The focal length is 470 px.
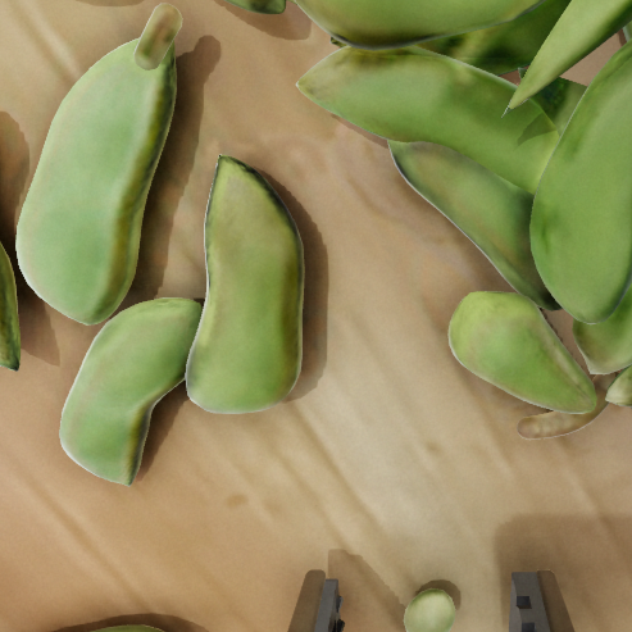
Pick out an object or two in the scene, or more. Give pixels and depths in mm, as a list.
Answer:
- bean (426, 612): 91 mm

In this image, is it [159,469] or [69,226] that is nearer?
[69,226]

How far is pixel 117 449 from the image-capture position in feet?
0.286

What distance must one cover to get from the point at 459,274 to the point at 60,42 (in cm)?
6.6

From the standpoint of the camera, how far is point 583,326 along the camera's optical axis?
2.35 inches

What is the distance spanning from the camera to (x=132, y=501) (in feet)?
0.336

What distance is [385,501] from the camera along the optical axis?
0.091 metres

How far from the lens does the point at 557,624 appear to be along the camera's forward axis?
0.074 meters

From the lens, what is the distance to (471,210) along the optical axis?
56mm

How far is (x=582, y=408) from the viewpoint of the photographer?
0.069 meters

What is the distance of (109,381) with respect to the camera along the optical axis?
77 mm

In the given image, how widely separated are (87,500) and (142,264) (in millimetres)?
48

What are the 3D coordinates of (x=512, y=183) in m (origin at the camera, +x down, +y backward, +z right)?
(-0.017, -0.054, 0.026)

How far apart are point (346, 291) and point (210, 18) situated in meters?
0.044

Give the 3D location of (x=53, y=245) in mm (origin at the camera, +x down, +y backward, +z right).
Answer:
(-11, -70, -32)
